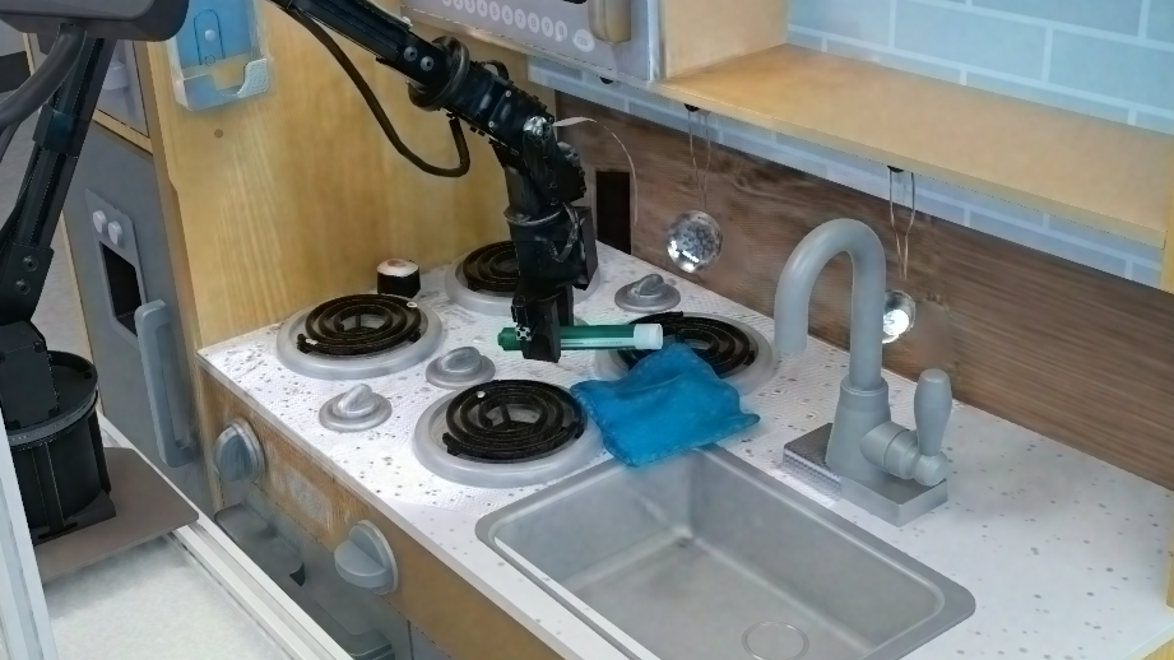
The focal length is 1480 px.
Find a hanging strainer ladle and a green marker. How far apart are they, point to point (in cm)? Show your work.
Hanging strainer ladle: at (687, 268), depth ≈ 117.6 cm
Green marker: at (636, 334), depth ≈ 101.5 cm
Gap in the image plane ≈ 7.9 cm
Depth gap = 117.6 − 101.5 = 16.1 cm
Distance = √(gap in the image plane² + depth gap²) = √(7.9² + 16.1²) = 17.9 cm
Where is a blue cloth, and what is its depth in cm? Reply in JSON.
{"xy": [641, 417], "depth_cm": 102.8}
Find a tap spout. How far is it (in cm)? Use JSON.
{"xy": [788, 334], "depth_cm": 86.3}
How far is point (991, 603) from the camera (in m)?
0.841
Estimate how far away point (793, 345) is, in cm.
86.6
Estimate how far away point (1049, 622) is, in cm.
82.2
